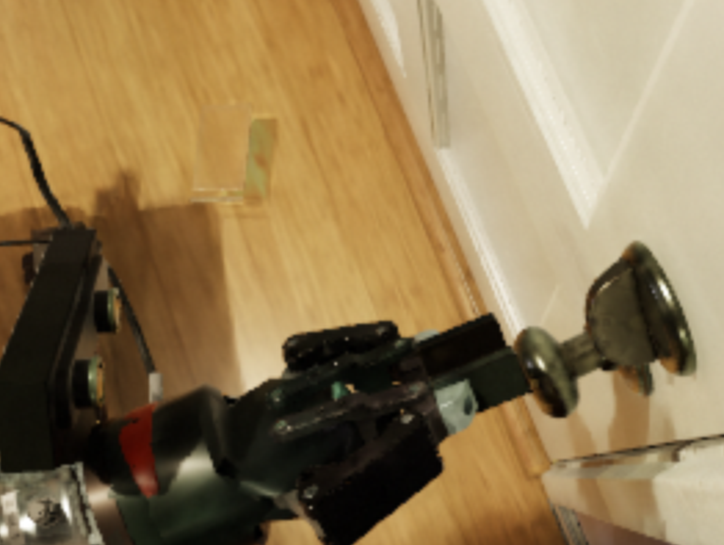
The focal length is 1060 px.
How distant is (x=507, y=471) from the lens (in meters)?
1.446

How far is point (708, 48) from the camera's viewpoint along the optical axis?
0.288 meters

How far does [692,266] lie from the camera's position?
389mm

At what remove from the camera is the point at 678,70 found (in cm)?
31.9

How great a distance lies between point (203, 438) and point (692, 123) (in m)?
0.227

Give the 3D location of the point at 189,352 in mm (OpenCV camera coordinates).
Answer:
(-243, 113, 1522)

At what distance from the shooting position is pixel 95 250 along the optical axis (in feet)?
1.618

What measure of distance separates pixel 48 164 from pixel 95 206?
0.322ft

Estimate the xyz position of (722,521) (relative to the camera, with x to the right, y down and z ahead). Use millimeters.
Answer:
(146, 101, 422)

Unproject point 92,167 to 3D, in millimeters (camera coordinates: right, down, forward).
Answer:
(-395, -155, 1589)

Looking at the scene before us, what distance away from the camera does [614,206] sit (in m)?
0.474

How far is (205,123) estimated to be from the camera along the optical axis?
1490 millimetres

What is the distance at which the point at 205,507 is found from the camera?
16.79 inches

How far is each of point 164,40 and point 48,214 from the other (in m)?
0.312

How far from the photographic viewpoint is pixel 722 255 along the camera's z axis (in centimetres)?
34.8
